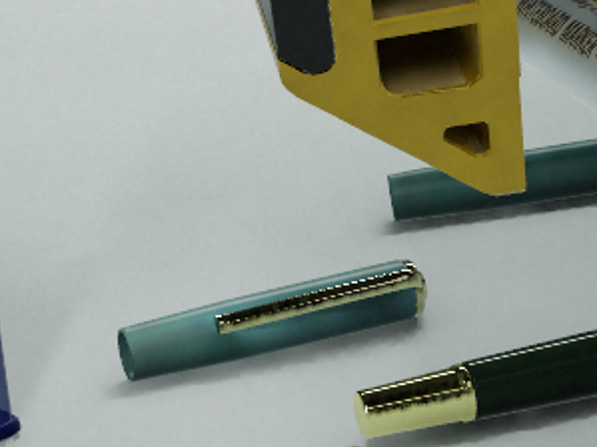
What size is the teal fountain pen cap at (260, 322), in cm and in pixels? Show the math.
Actual span ≈ 6.3 cm
Endpoints: (119, 356), (424, 284)
Apparent span = √((424 − 119)² + (356 − 284)²) = 313 px
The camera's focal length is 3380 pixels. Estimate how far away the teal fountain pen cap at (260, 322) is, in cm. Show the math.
Distance = focal length × actual span / apparent span = 3380 × 6.3 / 313 = 68.0 cm
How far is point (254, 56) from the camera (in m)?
1.015
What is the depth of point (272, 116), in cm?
92.0
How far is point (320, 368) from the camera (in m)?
0.662
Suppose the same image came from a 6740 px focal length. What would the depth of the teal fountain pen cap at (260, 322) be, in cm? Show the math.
Distance = focal length × actual span / apparent span = 6740 × 6.3 / 313 = 135.7 cm
